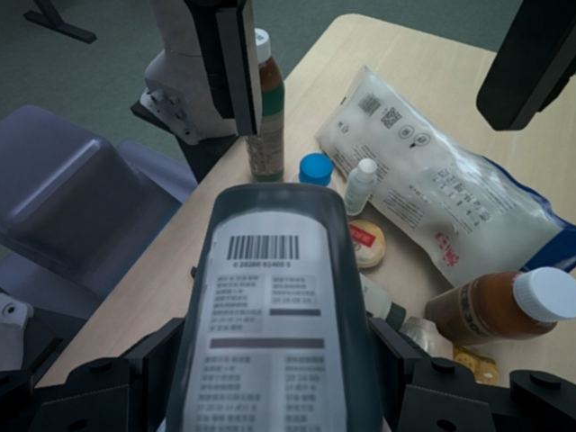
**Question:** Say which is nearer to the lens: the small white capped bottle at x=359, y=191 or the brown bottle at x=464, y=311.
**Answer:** brown bottle

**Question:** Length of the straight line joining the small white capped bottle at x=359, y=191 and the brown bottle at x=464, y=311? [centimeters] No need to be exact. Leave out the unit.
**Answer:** 18

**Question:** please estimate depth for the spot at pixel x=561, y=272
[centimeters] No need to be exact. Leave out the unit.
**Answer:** 22

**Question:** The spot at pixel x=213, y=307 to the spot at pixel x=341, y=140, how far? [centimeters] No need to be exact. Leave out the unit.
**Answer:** 41

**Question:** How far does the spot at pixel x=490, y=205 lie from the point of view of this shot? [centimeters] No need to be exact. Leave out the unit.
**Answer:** 32

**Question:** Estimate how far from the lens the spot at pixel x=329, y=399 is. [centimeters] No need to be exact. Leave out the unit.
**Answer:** 8

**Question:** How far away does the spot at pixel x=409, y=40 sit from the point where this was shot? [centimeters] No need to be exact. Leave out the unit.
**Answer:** 64

